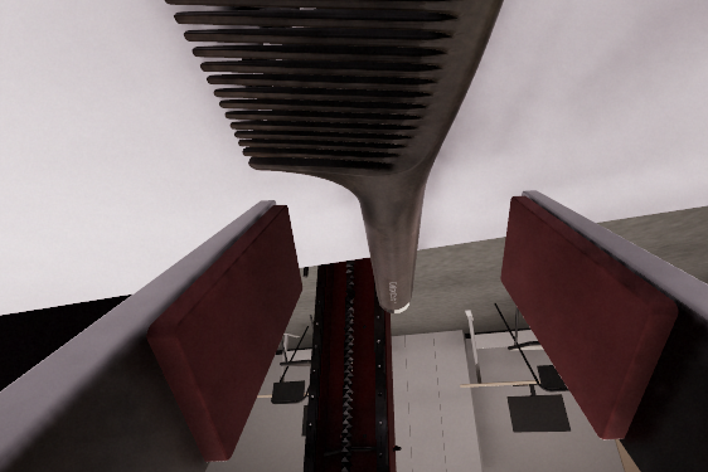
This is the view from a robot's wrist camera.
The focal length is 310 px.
> Operator question: is pixel (x=18, y=205) on the right of the gripper?
No.
> How far away from the fingertips is pixel (x=358, y=176), in cm? Just the number.
2.0
> Compute the lateral displacement of pixel (x=483, y=115) from the center of the fingertips. [cm] Just the number. Positive means right.
2.1
> In the wrist camera, up or down from the end effector centerline, how far is pixel (x=483, y=115), in cm? Just the number. Count up as positive.
2.9
